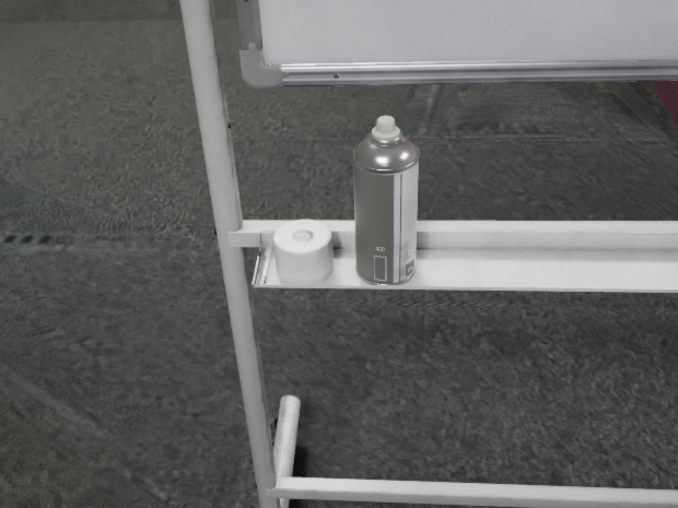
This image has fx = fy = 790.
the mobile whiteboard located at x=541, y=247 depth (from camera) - 3 ft
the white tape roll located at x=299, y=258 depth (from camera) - 3 ft
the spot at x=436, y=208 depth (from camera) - 7 ft
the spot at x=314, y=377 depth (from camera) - 5 ft
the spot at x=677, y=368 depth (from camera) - 5 ft
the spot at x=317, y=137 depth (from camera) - 8 ft
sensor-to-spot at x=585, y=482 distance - 5 ft
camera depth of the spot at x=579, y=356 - 6 ft
